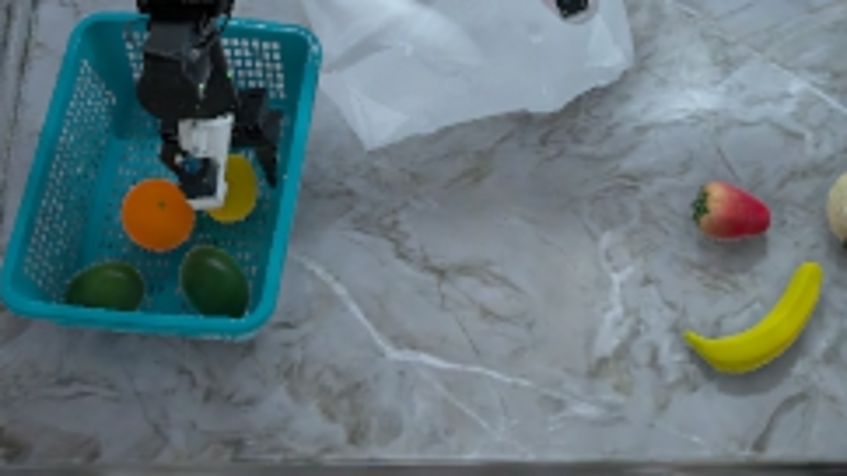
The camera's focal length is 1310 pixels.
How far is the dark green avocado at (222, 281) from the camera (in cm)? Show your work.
Actual span ≈ 6.7 cm
Edge pixels: (179, 281), (248, 281)
Apparent span = 248 - 179 = 69 px
Distance = focal length × actual span / apparent span = 1310 × 6.7 / 69 = 127.2 cm
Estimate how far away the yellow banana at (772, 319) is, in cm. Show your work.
Actual span ≈ 13.5 cm
Edge pixels: (704, 360), (818, 293)
Apparent span = √((818 - 704)² + (360 - 293)²) = 132 px
Distance = focal length × actual span / apparent span = 1310 × 13.5 / 132 = 134.0 cm
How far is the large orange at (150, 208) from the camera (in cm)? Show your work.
Actual span ≈ 7.3 cm
Edge pixels: (131, 189), (183, 241)
Apparent span = √((183 - 131)² + (241 - 189)²) = 74 px
Distance = focal length × actual span / apparent span = 1310 × 7.3 / 74 = 129.2 cm
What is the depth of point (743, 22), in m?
1.466
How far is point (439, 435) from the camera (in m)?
1.252
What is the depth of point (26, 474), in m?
1.259
